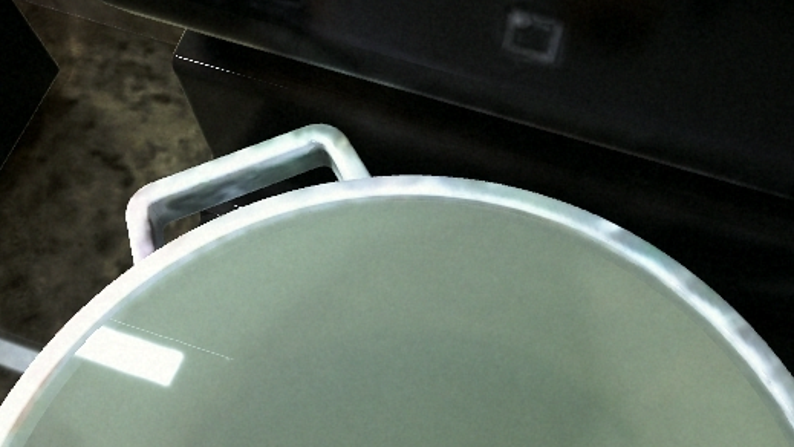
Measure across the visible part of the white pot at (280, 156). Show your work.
Physical size: about 7.7 cm
Edge pixels: (128, 229), (351, 146)
Apparent size = sqrt((351 - 128)^2 + (229 - 146)^2) = 238 px
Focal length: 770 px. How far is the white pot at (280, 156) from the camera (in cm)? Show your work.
Distance from the camera = focal length * physical size / apparent size = 770 * 7.7 / 238 = 24.9 cm
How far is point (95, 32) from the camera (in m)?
0.492
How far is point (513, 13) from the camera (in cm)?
19.9
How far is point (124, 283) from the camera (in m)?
0.226
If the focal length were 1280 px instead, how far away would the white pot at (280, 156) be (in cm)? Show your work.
Distance from the camera = focal length * physical size / apparent size = 1280 * 7.7 / 238 = 41.4 cm
